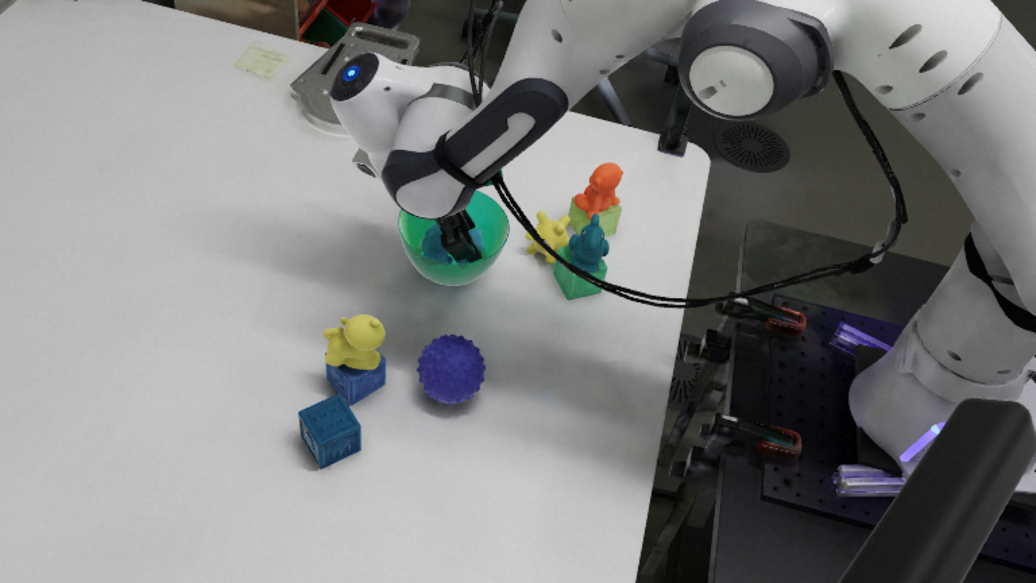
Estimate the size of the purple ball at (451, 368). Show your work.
Physical size ≈ 8.4 cm
Endpoints: (447, 403), (455, 334)
Size in pixels = √((455 − 447)² + (403 − 334)²) = 69 px
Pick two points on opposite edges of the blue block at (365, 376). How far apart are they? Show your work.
Physical size ≈ 7.2 cm
Endpoints: (331, 385), (385, 371)
Size in pixels = √((385 − 331)² + (385 − 371)²) = 56 px
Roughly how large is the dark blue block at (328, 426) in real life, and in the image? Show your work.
Physical size ≈ 7.4 cm
Endpoints: (317, 403), (344, 458)
Size in pixels = √((344 − 317)² + (458 − 403)²) = 61 px
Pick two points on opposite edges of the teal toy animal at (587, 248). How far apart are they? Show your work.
Physical size ≈ 6.4 cm
Endpoints: (581, 229), (596, 271)
Size in pixels = √((596 − 581)² + (271 − 229)²) = 45 px
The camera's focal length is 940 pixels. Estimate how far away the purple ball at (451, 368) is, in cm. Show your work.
Depth = focal length × physical size ÷ size in pixels = 940 × 8.4 ÷ 69 = 114.4 cm
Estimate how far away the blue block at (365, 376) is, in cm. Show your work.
Depth = focal length × physical size ÷ size in pixels = 940 × 7.2 ÷ 56 = 120.9 cm
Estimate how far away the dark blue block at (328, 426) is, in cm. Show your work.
Depth = focal length × physical size ÷ size in pixels = 940 × 7.4 ÷ 61 = 114.0 cm
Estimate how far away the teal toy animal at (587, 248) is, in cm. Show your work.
Depth = focal length × physical size ÷ size in pixels = 940 × 6.4 ÷ 45 = 133.7 cm
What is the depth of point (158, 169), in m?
1.392
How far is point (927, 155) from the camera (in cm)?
269.6
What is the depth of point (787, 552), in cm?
99.0
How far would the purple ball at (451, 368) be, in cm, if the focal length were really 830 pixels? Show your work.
Depth = focal length × physical size ÷ size in pixels = 830 × 8.4 ÷ 69 = 101.0 cm
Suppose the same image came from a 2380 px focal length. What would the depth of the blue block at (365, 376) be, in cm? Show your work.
Depth = focal length × physical size ÷ size in pixels = 2380 × 7.2 ÷ 56 = 306.0 cm
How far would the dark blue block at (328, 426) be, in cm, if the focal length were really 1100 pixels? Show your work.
Depth = focal length × physical size ÷ size in pixels = 1100 × 7.4 ÷ 61 = 133.4 cm
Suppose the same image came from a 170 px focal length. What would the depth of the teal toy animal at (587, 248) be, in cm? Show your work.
Depth = focal length × physical size ÷ size in pixels = 170 × 6.4 ÷ 45 = 24.2 cm
